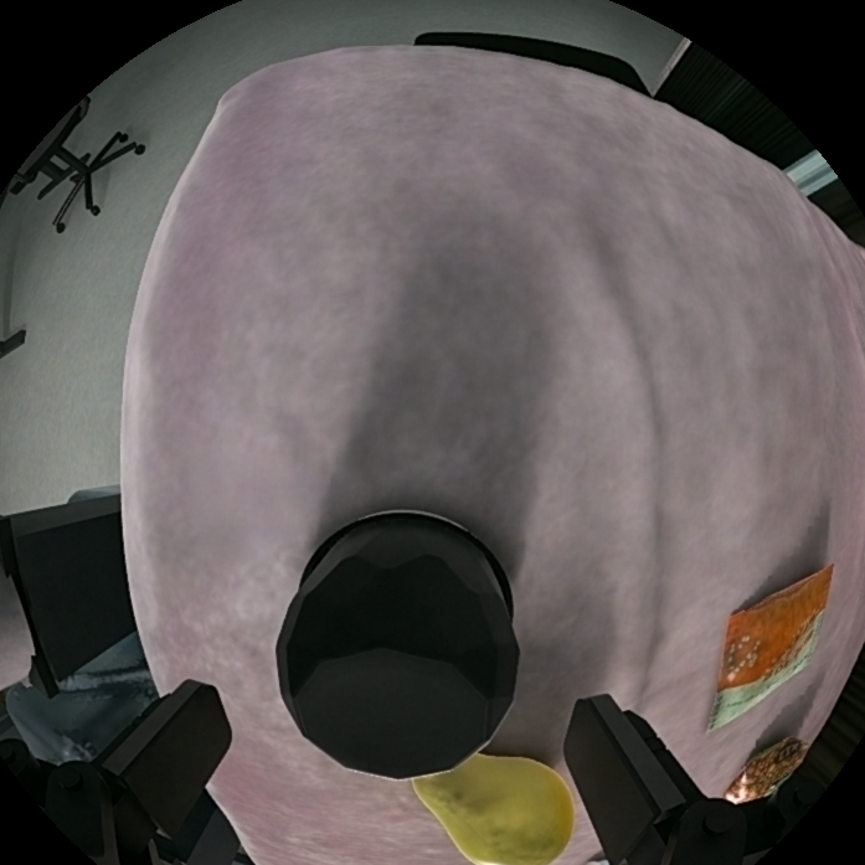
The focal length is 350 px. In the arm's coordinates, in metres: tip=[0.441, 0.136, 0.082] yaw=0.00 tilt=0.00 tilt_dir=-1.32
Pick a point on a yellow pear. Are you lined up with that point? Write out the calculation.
Yellow pear: pixel (520, 838)
Spot straight below the gripper: (405, 610)
Error right in the picture ≈ 0.049 m
Error up in the picture ≈ -0.100 m
Picture right, in the arm's axes = (cos(yaw), sin(yaw)) = (cos(0.00), sin(0.00)) = (1.000, 0.000)
Picture up, in the arm's axes = (-sin(yaw), cos(yaw)) = (0.000, 1.000)
Move = error right * picture right + error up * picture up = 0.049 * (1.000, 0.000) + (-0.100) * (0.000, 1.000) = (0.049, -0.100) m
Target = tip + move = (0.441, 0.136) + (0.049, -0.100) = (0.490, 0.036) m
Length of the move = sqrt(0.049^2 + (-0.100)^2) = 0.111 m
Lined up (within 0.02 m)? 0.111 >= 0.02, so no
